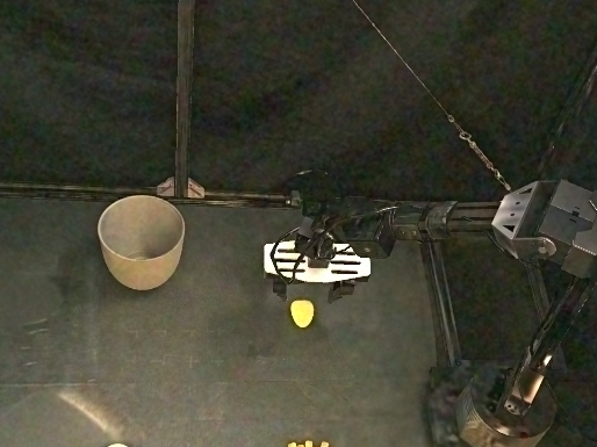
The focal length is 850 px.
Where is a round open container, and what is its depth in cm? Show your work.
Pixel: (151, 238)
Edge pixels: (141, 195), (141, 289)
Apparent span = 289 - 195 = 94 px
Physical span ~ 14.3 cm
Distance = focal length * physical span / apparent span = 850 * 14.3 / 94 = 129.3 cm
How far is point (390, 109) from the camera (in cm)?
131.7
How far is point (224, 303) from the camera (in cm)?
132.0
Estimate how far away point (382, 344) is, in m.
1.33
